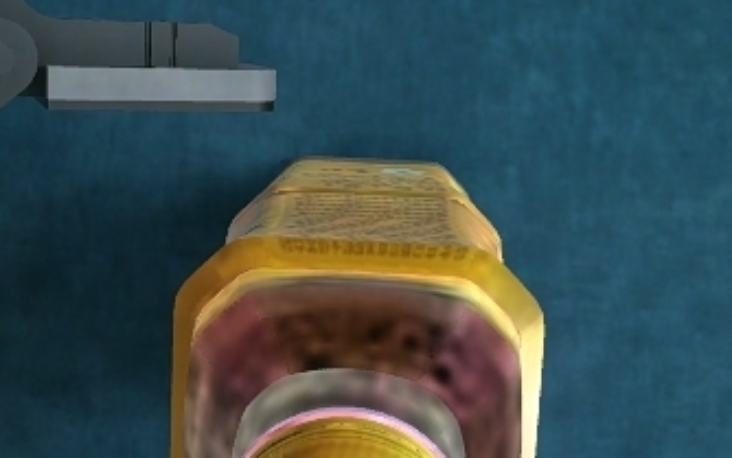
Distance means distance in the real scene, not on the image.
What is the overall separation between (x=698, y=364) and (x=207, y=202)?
0.471ft

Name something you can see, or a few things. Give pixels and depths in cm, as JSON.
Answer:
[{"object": "yellow tea bottle", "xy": [329, 246], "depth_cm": 19.6}]

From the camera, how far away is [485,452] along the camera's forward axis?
0.178 meters

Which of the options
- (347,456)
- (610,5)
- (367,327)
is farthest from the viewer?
(610,5)

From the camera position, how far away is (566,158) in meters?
0.332

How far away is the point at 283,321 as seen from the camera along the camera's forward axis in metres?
0.178

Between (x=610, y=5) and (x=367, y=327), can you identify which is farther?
(x=610, y=5)

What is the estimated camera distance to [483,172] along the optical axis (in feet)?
1.093

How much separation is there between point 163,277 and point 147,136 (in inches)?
1.57

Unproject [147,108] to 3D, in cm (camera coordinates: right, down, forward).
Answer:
(-3.4, -1.9, 18.7)

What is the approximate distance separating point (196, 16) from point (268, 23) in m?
0.020

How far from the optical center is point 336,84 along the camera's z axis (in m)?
0.329

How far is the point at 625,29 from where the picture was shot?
1.072 ft

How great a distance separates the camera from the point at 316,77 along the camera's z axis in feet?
1.079

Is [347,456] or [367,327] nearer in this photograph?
[347,456]

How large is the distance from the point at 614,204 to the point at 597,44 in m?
0.044

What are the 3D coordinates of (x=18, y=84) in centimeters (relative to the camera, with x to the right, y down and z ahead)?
(-5.2, -2.2, 17.8)

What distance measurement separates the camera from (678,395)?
0.343m
